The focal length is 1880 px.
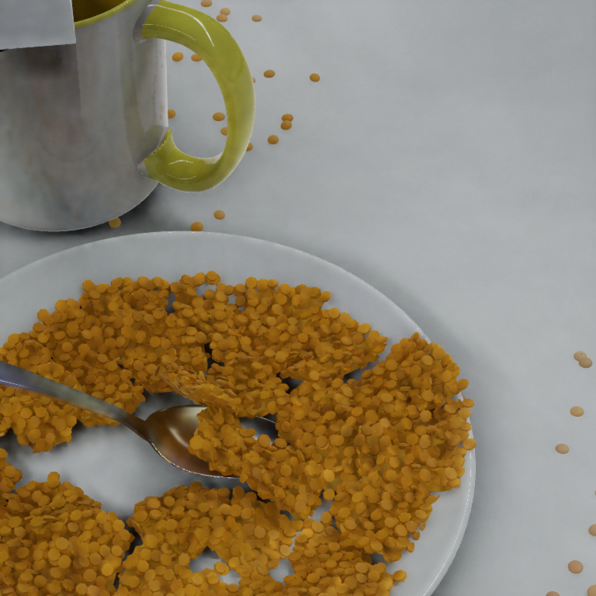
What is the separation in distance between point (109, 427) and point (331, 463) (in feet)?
0.247

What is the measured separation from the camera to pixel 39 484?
0.600 meters

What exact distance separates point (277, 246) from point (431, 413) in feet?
0.286

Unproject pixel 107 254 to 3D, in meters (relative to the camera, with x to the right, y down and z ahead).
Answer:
(-0.066, -0.015, 0.653)

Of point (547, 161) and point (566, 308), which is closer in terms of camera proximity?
point (566, 308)

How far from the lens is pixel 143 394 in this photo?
62.9cm

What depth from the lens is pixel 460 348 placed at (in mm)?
652

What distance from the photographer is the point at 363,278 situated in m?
0.674

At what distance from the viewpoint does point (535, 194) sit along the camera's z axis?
70.4 centimetres

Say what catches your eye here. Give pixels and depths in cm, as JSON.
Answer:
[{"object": "spoon", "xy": [161, 429], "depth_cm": 60.1}]

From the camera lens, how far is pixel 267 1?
0.777 m

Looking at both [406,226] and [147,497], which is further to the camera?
[406,226]

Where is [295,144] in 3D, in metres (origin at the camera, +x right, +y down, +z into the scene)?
(-0.001, -0.059, 0.719)

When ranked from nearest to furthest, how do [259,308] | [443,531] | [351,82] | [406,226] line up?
[443,531] → [259,308] → [406,226] → [351,82]

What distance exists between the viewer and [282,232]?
0.688m

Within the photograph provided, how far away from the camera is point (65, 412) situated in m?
0.611

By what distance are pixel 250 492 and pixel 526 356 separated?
0.386 ft

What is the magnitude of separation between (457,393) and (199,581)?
10.4cm
